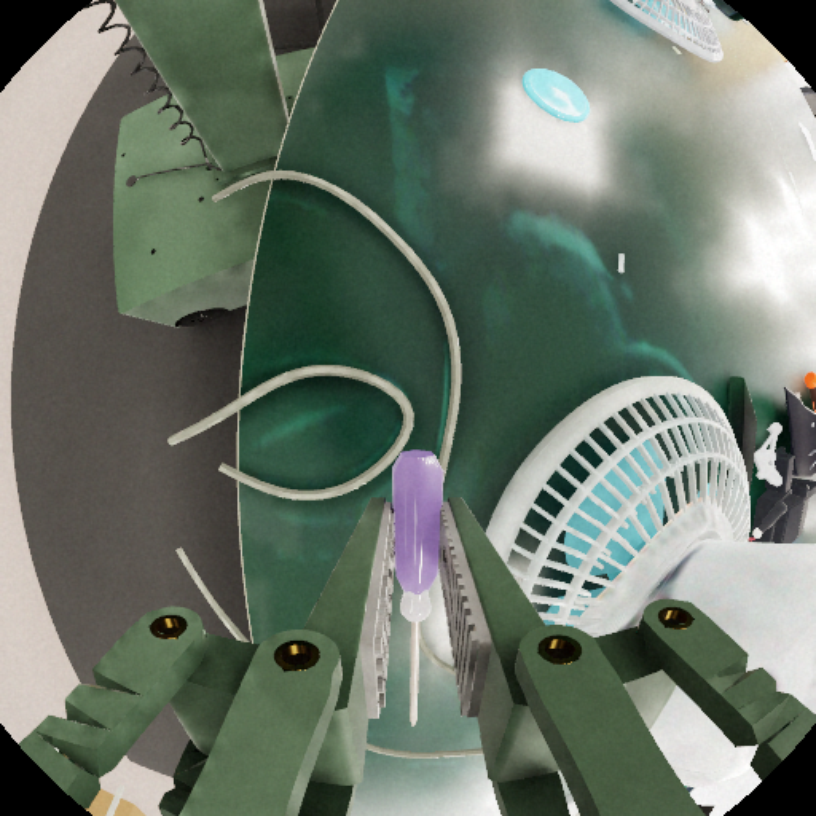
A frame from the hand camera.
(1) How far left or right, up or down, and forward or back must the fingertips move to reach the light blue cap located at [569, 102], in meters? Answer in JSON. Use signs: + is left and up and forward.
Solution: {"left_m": -0.105, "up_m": 0.240, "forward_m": 0.068}
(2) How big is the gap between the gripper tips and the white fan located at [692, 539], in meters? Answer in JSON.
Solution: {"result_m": 0.133}
